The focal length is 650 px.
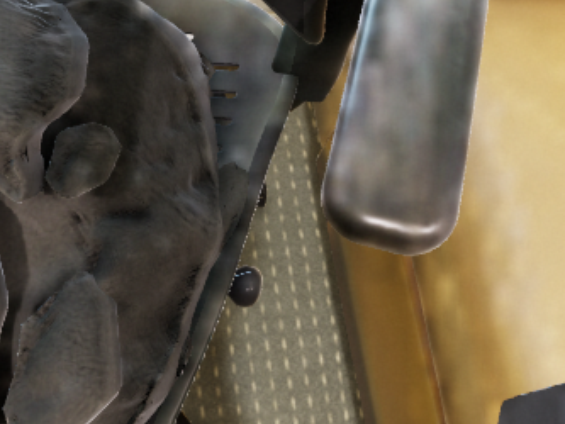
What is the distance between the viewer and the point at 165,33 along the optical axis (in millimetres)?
466

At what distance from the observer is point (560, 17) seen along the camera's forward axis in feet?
2.105

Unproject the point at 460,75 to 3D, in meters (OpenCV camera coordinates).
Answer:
(0.068, -0.053, 0.258)

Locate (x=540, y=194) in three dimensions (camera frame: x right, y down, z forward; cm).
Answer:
(21.8, -1.4, 56.6)

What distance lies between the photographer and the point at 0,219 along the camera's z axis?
35.6 centimetres

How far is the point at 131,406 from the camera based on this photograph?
14.85 inches

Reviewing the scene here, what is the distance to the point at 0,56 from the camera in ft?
1.102

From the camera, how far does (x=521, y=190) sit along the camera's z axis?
22.26 inches

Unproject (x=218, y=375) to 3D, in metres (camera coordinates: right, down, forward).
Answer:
(-0.091, 0.228, 0.889)

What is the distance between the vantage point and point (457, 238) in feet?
1.900

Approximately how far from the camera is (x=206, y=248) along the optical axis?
1.399 feet

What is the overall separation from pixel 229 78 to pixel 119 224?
0.619 feet

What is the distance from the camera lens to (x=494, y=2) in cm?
63.8

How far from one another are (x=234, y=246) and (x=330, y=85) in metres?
0.164

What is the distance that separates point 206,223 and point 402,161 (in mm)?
216
